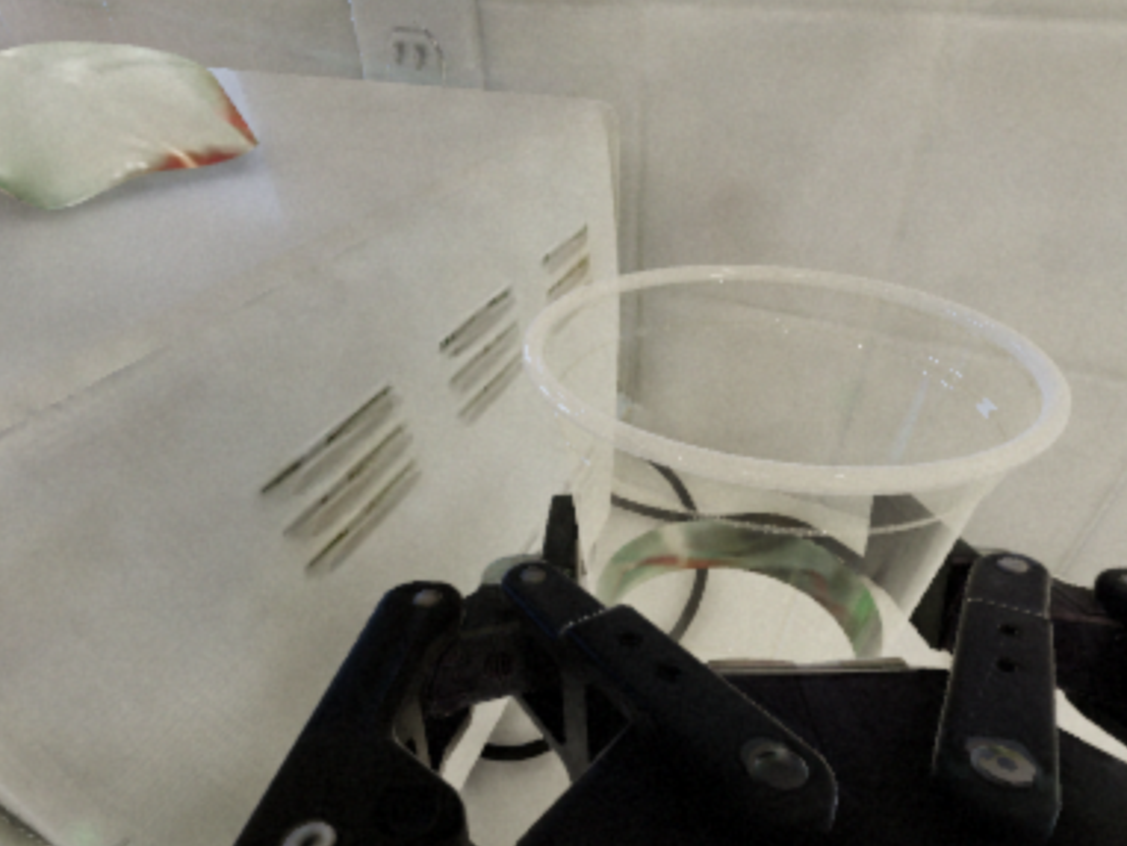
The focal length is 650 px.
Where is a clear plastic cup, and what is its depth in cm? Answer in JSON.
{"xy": [709, 408], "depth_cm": 16.5}
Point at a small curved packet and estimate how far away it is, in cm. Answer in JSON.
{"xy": [25, 116], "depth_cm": 12.2}
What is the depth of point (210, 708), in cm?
10.5
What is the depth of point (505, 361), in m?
0.176
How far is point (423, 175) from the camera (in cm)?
14.1
